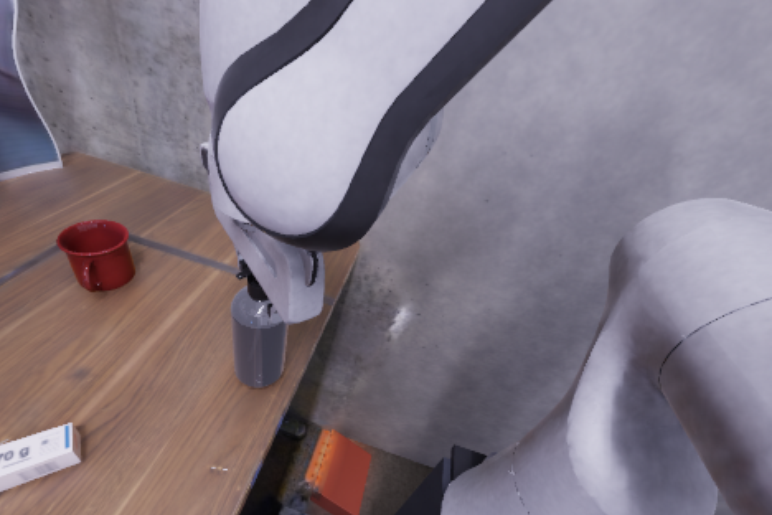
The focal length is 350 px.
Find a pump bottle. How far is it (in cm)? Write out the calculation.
Pixel: (249, 350)
Endpoints: (232, 336), (287, 336)
Span in pixels = 287 - 232 = 55 px
Real span ≈ 6.5 cm
Depth = focal length × real span / span in pixels = 350 × 6.5 / 55 = 41.4 cm
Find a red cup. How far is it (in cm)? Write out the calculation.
Pixel: (94, 255)
Endpoints: (89, 221), (102, 292)
Span in pixels = √((102 - 89)² + (292 - 221)²) = 72 px
Real span ≈ 11.5 cm
Depth = focal length × real span / span in pixels = 350 × 11.5 / 72 = 55.9 cm
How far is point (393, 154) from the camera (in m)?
0.148
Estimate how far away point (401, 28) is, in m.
0.122
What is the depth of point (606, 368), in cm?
24.8
